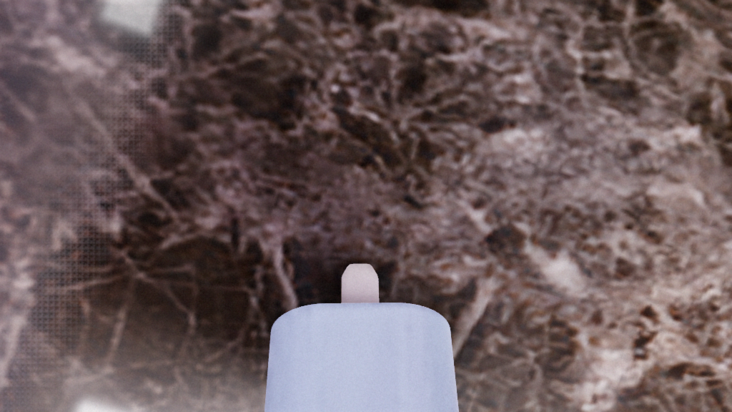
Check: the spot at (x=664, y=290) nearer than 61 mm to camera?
no
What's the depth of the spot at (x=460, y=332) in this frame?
141 mm
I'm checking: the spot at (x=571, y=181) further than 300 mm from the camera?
no
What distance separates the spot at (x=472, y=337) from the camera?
141 mm
